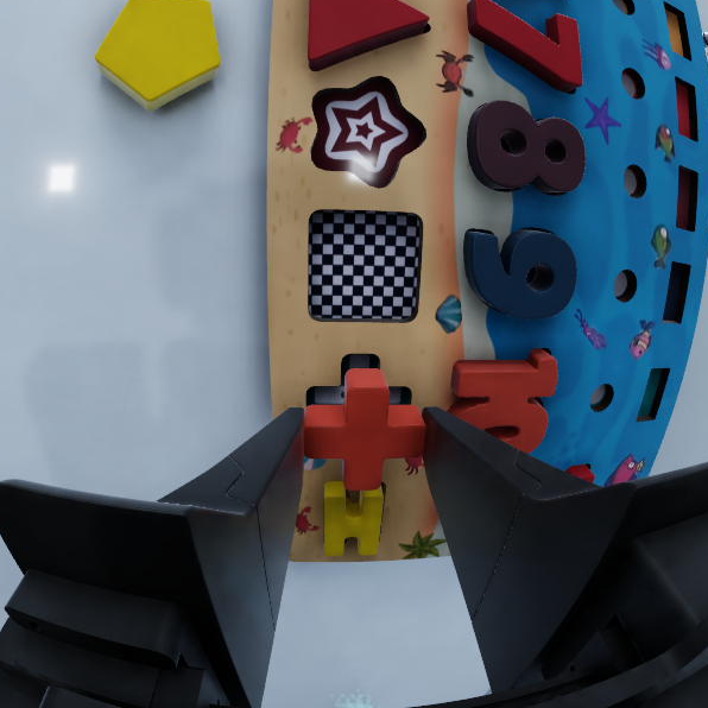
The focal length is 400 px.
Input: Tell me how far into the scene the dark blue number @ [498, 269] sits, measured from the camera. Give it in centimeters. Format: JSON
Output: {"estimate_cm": 11.1}
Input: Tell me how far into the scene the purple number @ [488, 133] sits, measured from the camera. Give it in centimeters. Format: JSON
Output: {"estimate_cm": 9.8}
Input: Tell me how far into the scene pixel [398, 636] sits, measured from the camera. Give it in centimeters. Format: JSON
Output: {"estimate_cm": 24.7}
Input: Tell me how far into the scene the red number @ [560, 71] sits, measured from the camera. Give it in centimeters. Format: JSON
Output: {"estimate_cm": 9.1}
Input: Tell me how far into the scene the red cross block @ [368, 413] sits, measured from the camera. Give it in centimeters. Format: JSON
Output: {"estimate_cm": 10.1}
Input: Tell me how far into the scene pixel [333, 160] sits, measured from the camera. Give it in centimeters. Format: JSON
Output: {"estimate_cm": 10.9}
